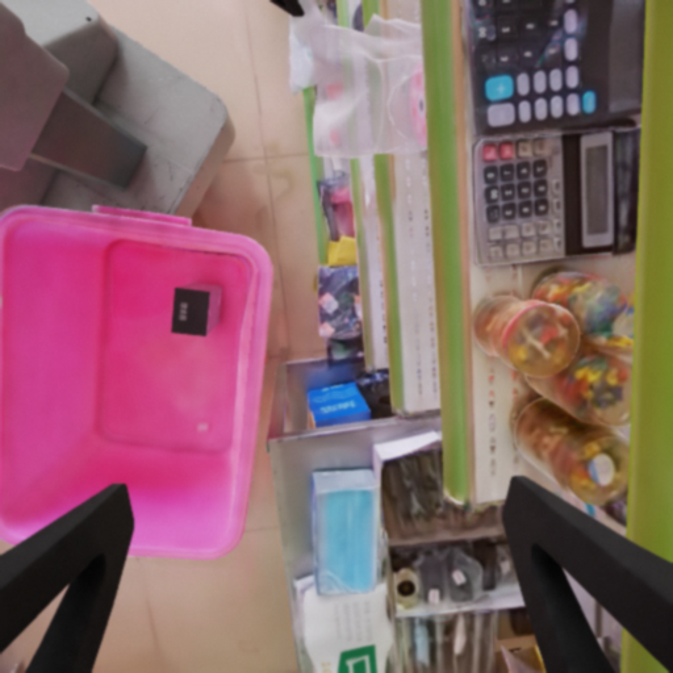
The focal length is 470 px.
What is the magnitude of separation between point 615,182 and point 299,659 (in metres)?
0.884

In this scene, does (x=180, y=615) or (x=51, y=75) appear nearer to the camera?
(x=51, y=75)

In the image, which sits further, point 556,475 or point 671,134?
point 556,475

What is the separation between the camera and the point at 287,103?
1.352 m

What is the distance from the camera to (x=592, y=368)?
1.201ft

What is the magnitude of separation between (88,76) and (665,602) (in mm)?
1260

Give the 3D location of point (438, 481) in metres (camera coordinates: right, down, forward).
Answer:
(0.168, 0.239, 0.767)

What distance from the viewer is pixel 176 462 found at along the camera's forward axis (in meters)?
1.008

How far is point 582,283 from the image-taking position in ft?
1.297

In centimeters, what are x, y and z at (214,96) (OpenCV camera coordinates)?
(-28.6, -56.5, 109.7)

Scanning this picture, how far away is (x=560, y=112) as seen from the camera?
40.1cm

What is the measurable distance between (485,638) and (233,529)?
47.9 centimetres

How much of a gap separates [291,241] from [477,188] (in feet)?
3.451

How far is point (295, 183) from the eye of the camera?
1.395 metres

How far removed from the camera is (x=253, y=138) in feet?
4.463

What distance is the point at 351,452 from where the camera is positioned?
2.518 feet

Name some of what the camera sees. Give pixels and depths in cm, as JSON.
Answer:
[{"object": "mask bag", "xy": [329, 638], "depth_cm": 76.2}, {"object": "clear jar", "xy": [551, 330], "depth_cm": 37.5}, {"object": "blue face mask pack", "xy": [343, 551], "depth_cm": 74.3}]

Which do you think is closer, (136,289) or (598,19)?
(598,19)
